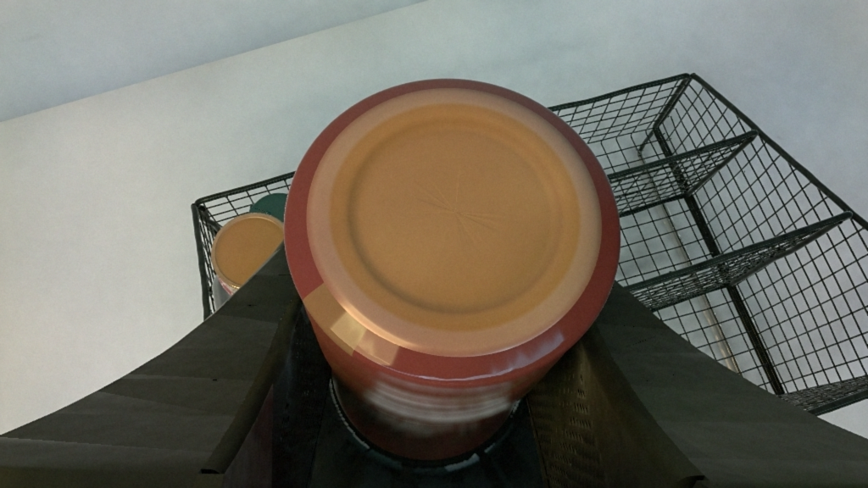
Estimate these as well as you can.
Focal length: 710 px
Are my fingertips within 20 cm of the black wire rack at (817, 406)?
No
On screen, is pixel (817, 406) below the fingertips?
Yes
